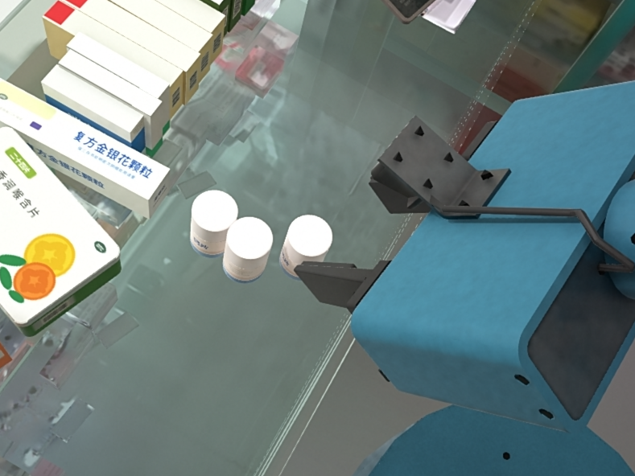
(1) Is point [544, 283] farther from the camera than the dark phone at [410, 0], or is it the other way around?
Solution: dark phone at [410, 0]
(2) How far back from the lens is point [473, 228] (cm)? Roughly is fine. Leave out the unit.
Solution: 30
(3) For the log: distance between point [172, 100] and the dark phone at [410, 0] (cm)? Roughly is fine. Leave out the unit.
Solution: 31
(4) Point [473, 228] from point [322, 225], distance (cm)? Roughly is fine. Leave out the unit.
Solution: 43
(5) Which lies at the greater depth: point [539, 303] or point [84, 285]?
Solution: point [84, 285]
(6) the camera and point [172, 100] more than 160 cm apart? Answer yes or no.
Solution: no
